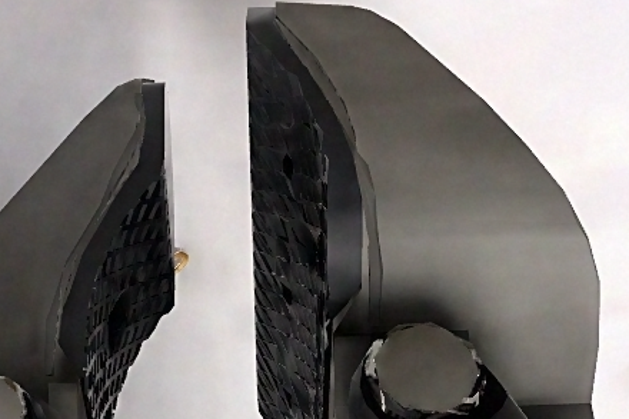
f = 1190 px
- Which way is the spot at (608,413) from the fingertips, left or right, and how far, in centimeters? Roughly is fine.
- 9 cm right.
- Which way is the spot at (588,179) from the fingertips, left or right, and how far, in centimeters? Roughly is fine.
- 7 cm right.
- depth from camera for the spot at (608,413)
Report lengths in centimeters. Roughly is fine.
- 27 cm.
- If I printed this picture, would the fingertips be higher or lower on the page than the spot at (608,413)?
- Higher.
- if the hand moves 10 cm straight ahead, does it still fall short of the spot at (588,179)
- No.
